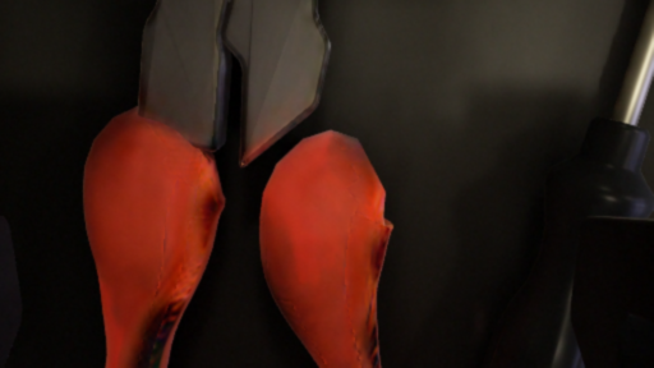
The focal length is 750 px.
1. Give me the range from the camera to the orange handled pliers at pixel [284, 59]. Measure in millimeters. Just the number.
114
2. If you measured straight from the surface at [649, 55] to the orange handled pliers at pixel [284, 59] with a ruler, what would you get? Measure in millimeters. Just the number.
57
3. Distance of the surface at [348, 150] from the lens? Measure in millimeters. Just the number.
116
